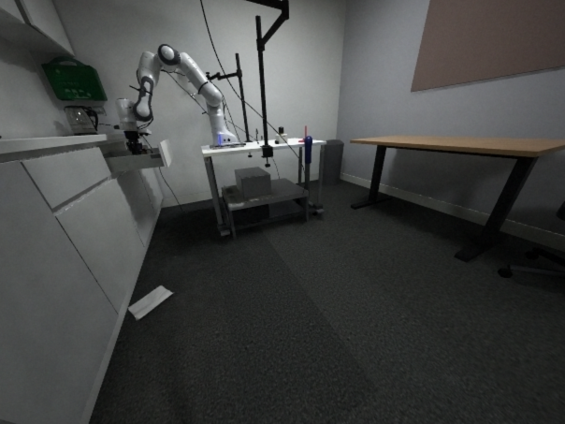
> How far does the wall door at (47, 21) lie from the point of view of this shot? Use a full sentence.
From where the picture was taken, the wall door at (47, 21) is about 1307 mm away.
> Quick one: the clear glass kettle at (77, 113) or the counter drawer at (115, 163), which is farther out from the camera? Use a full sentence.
Of the counter drawer at (115, 163) and the clear glass kettle at (77, 113), the more distant from the viewpoint is the clear glass kettle.
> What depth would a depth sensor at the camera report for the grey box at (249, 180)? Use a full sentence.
The estimated depth of the grey box at (249, 180) from the camera is 1570 mm.
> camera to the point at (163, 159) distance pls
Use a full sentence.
The point at (163, 159) appears at a camera distance of 1200 mm.
